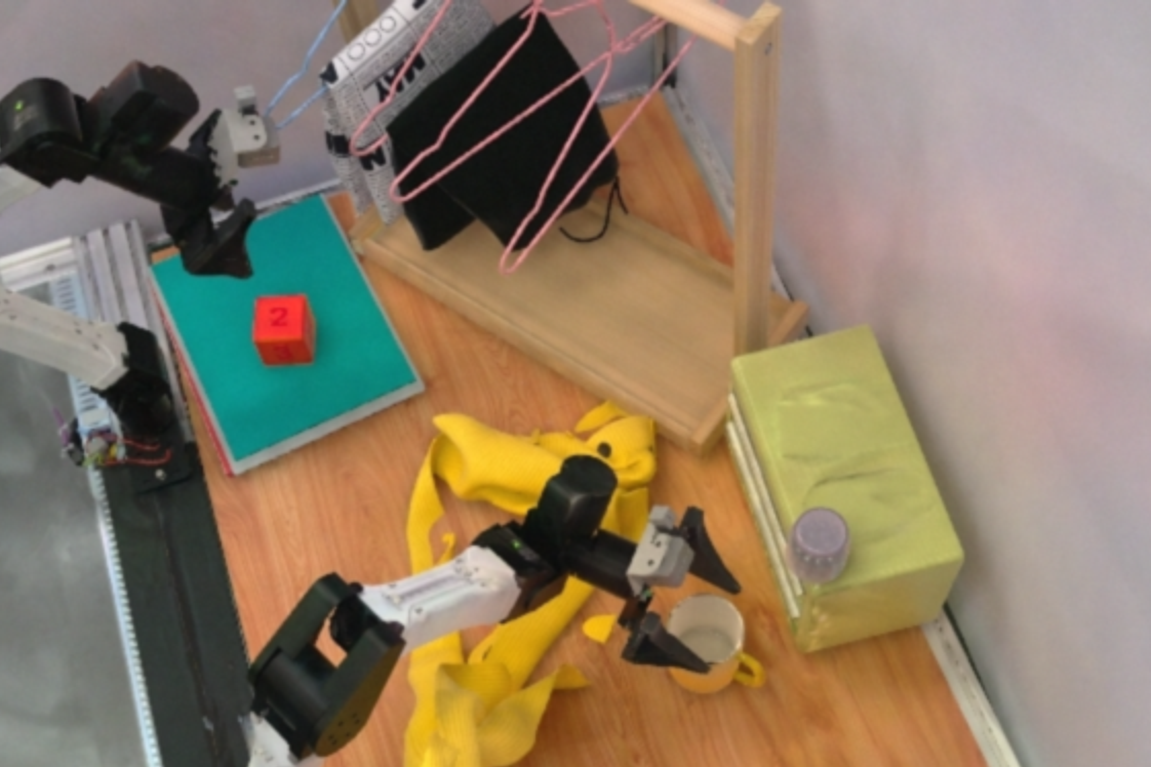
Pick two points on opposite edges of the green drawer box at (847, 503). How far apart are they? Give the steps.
Real size: about 31.9 cm
Edge pixels: (792, 342), (891, 631)
Apparent size = sqrt((891 - 792)^2 + (631 - 342)^2) = 305 px
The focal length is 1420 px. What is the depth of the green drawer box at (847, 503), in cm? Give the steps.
Distance = focal length * real size / apparent size = 1420 * 31.9 / 305 = 148.5 cm
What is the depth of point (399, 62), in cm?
150.0
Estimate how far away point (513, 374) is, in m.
1.711
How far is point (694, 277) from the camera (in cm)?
173.3
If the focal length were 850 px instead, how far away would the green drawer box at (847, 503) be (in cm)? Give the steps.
Distance = focal length * real size / apparent size = 850 * 31.9 / 305 = 88.9 cm
